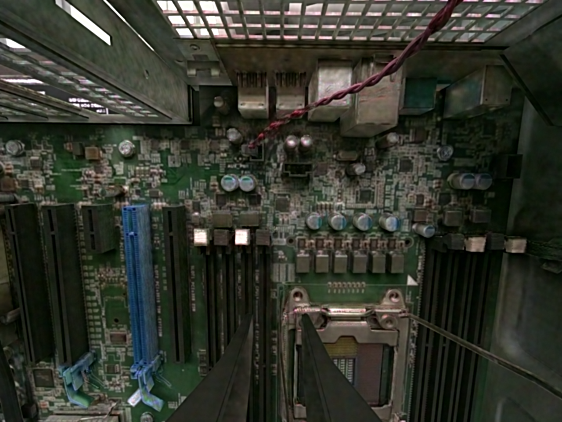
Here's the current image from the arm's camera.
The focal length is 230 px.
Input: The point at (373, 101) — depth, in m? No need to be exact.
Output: 0.10 m
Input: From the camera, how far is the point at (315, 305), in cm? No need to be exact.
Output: 14 cm
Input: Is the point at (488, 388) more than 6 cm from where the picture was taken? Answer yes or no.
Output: yes
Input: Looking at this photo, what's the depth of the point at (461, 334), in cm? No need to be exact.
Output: 14 cm
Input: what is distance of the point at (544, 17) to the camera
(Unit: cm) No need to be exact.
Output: 7 cm
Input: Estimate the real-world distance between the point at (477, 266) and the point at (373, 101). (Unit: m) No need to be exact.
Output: 0.11 m
